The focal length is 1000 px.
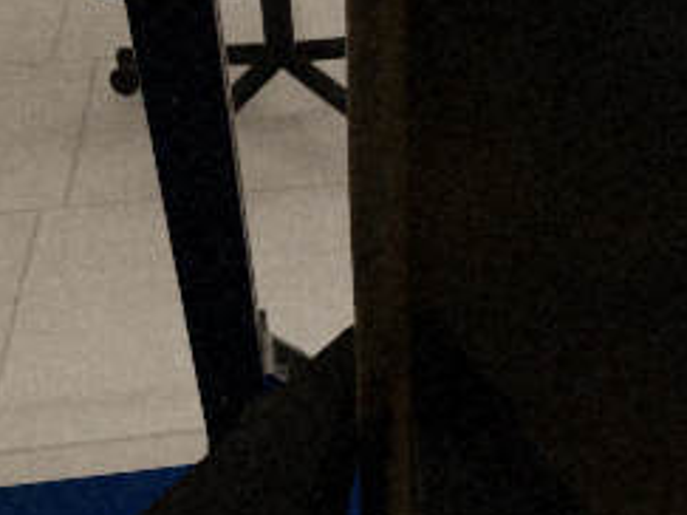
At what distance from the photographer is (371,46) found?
90 mm

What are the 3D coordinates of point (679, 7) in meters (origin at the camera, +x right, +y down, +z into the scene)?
(0.054, -0.040, 0.156)

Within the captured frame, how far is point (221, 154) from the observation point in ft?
0.835

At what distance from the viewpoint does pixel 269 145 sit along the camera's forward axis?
1.775m

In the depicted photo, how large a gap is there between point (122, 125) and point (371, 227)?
180.2 cm

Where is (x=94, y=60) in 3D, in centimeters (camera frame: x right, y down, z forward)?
(-49.5, -39.5, 203.4)

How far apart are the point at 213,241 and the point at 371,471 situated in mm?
161

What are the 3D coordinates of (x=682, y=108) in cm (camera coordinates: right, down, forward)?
(5.9, -2.6, 16.8)

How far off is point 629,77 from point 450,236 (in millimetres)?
45

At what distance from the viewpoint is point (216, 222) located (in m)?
0.269

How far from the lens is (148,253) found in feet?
5.120

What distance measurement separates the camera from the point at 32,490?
1.023ft

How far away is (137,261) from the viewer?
5.073 ft

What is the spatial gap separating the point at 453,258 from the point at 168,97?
0.090m

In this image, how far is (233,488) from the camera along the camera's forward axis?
108mm

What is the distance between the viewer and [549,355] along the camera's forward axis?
0.676ft
